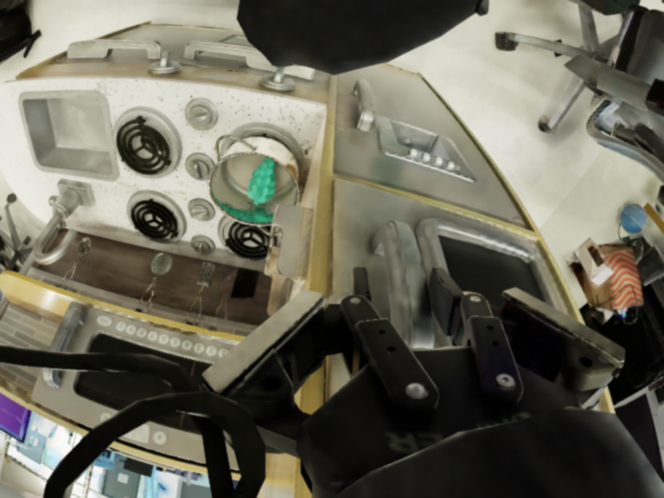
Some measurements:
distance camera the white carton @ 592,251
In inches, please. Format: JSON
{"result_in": 50.1}
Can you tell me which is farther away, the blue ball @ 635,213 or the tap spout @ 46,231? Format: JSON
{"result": "blue ball"}
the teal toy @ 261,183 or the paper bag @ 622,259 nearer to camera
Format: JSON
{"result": "teal toy"}
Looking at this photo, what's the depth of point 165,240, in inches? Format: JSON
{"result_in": 23.0}
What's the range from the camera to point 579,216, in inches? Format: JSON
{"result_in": 47.8}
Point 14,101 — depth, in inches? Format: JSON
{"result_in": 12.8}
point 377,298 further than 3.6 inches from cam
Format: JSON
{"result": true}
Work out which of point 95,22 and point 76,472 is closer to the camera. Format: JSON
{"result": "point 76,472"}
